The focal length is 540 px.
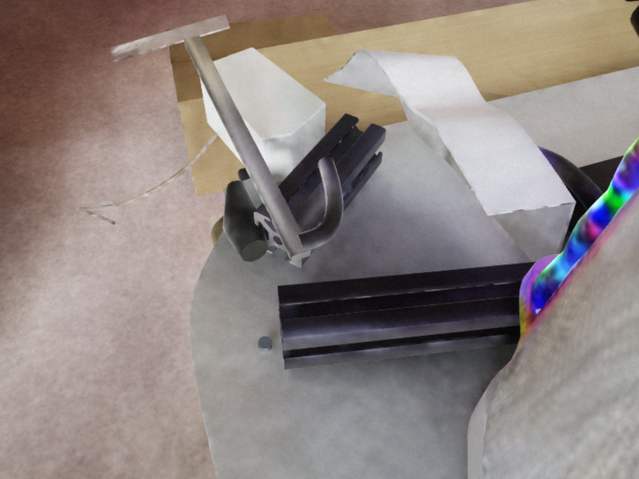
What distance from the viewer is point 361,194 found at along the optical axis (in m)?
0.287

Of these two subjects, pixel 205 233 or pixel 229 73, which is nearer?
pixel 229 73

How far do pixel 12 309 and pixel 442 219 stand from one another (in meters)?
1.080

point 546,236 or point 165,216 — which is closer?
point 546,236

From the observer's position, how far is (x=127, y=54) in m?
1.049

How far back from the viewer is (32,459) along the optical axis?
0.909 meters

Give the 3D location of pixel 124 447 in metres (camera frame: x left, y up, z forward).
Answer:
(0.333, -0.355, 0.928)

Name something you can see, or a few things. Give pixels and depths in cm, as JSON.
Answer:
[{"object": "long grey rod", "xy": [205, 67], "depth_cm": 28.0}]

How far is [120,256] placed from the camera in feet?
3.927

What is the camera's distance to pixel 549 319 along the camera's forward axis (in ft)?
0.532

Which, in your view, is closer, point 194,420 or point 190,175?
point 194,420

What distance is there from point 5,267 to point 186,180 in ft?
1.460

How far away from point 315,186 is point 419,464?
131 mm

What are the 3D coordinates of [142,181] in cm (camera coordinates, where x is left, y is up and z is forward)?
(44.2, 14.4, 135.3)

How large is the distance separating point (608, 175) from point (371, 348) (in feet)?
0.494

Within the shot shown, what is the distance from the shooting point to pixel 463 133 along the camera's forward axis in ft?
0.707

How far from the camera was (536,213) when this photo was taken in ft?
0.771

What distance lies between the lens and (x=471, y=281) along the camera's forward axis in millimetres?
217
